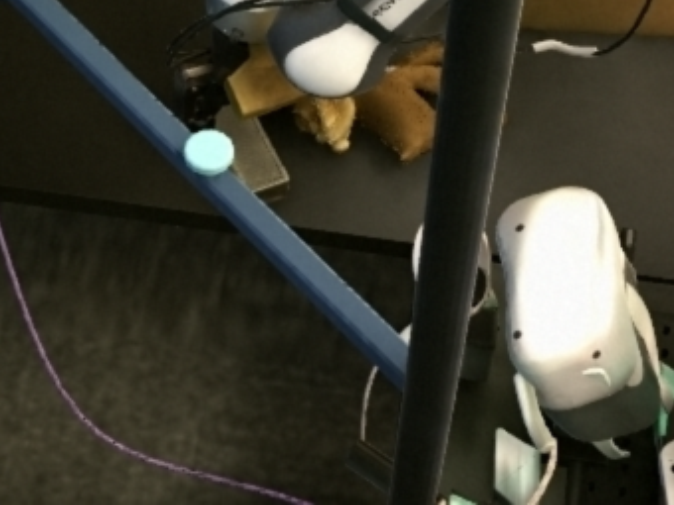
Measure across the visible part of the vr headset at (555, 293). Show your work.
Actual span ≈ 20.5 cm
Edges: (513, 204), (622, 435)
Span in the image = √((622 − 513)² + (435 − 204)²) = 255 px
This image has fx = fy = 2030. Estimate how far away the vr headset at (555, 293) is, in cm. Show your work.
Depth = focal length × actual span ÷ span in the image = 2030 × 20.5 ÷ 255 = 163.2 cm
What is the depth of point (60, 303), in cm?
271.6
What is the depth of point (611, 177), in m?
1.99
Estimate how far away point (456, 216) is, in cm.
105.6
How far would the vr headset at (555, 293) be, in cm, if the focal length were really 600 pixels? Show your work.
Depth = focal length × actual span ÷ span in the image = 600 × 20.5 ÷ 255 = 48.2 cm
